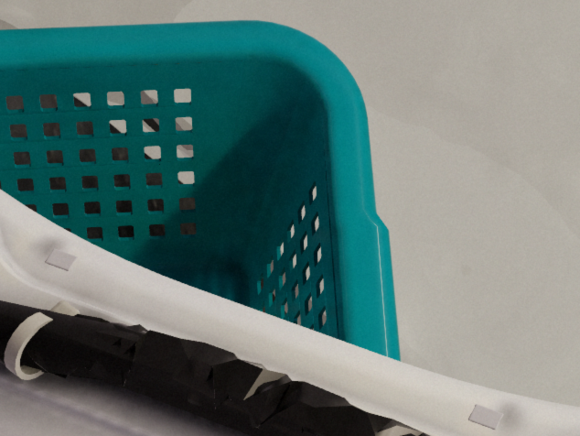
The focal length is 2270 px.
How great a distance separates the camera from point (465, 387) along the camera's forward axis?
1.274 feet

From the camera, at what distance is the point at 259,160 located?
74.1 centimetres

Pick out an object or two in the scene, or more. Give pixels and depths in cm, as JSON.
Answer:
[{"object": "teal plastic basket", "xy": [277, 149], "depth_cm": 73.2}]

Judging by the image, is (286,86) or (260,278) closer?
(286,86)

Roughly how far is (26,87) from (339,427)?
357 mm

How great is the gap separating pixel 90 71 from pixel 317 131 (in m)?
0.07

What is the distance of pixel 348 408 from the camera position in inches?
14.73

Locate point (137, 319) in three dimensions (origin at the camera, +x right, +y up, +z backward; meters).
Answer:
(-0.027, -0.018, -0.406)

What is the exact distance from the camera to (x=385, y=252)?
0.68m

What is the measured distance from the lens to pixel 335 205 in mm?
681

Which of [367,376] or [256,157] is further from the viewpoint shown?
[256,157]

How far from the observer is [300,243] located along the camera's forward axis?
71.6 cm

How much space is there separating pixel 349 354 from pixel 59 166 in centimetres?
35.8

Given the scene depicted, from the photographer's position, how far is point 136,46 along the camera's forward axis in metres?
0.70

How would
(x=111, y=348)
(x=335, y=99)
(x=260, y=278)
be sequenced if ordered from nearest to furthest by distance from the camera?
(x=111, y=348) → (x=335, y=99) → (x=260, y=278)

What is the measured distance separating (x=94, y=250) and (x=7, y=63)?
292mm

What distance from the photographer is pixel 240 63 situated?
70.8 cm

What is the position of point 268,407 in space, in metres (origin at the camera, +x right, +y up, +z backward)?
(-0.004, -0.031, -0.378)
